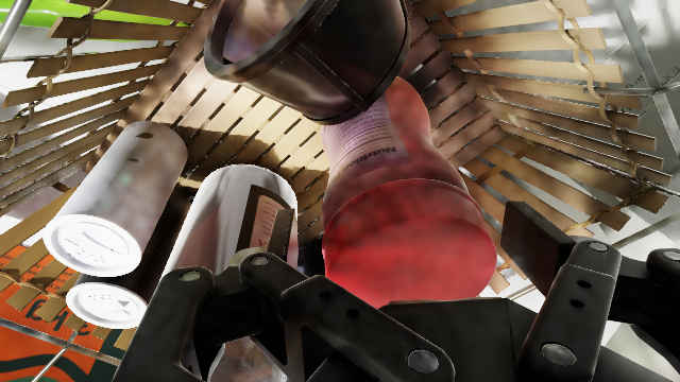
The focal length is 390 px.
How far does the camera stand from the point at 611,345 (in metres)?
0.512

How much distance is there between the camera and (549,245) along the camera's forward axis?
0.417ft

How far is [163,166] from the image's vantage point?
219 mm

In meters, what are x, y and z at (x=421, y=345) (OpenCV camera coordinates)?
(0.016, 0.030, 0.074)

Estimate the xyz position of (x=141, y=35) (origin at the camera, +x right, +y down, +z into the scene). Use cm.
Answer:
(-9.0, -7.1, 17.6)

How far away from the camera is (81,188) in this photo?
0.614 ft

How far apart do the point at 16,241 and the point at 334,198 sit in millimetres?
203

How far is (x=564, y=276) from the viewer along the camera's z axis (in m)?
0.094

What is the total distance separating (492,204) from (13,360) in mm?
354

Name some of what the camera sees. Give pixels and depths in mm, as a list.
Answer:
- cylindrical container (137,196): 192 mm

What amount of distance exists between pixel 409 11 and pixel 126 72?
0.489 ft

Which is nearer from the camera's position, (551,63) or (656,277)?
(656,277)

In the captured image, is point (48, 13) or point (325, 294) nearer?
point (325, 294)

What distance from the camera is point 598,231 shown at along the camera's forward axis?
0.317 meters

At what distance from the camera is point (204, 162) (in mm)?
259

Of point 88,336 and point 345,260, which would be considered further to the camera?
point 88,336

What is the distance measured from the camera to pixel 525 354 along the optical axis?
72 mm
